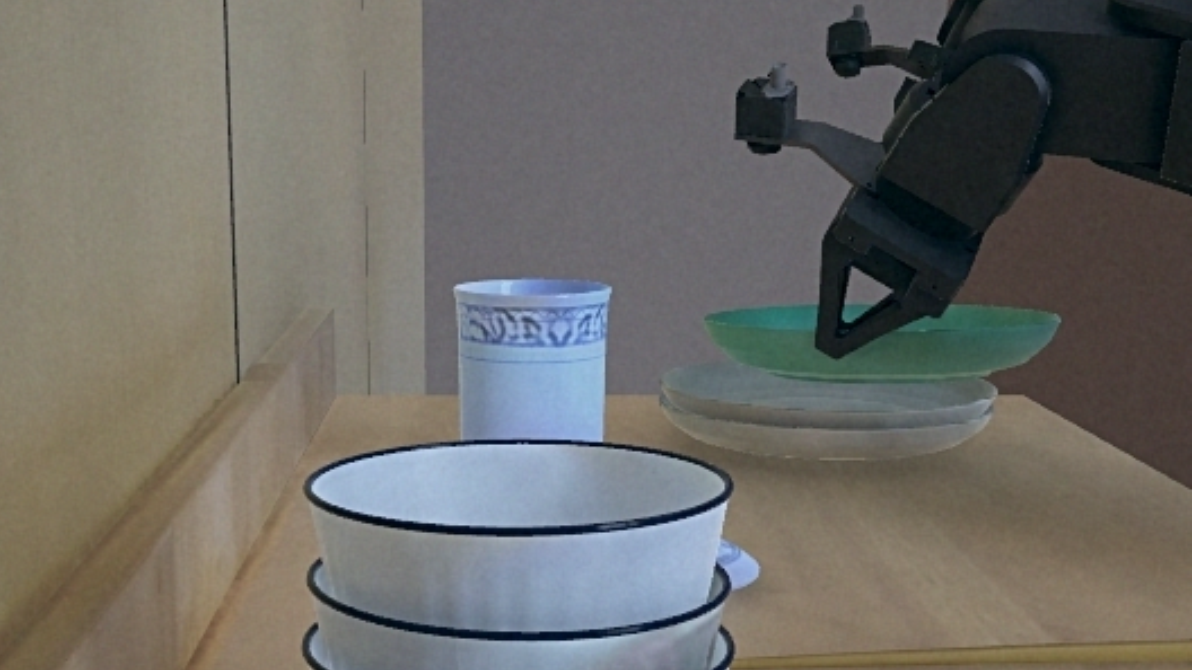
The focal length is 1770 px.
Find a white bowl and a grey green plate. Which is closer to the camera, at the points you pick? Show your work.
White bowl: at (511, 560), depth: about 41.9 cm
Grey green plate: at (723, 432), depth: about 100.2 cm
Comparison: 41.9 < 100.2
Answer: white bowl
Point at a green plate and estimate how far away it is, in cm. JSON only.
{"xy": [766, 337], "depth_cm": 95.1}
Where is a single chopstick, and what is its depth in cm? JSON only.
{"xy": [1132, 650], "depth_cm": 64.8}
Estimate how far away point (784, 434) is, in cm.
97.9
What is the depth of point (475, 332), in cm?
92.3
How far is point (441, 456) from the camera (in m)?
0.519
